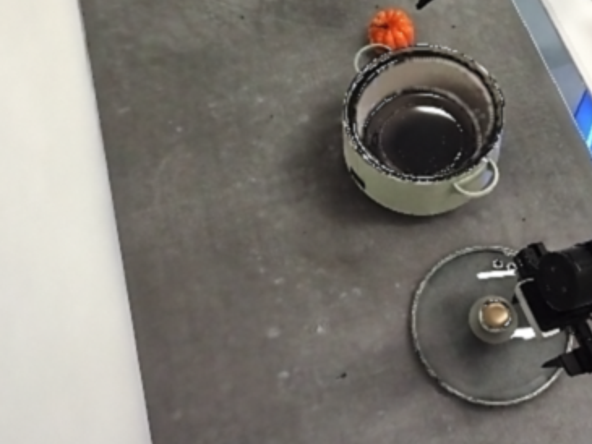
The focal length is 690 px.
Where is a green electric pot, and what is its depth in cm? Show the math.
Position in the image: (422, 162)
Edge pixels: (421, 215), (426, 45)
Span in the image = sqrt((426 - 421)**2 + (215 - 45)**2) = 170 px
True span ~ 26.5 cm
Depth = focal length * true span / span in the image = 690 * 26.5 / 170 = 107.6 cm
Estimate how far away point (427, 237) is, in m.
1.075
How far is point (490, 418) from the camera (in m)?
0.960
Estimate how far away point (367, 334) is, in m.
1.014
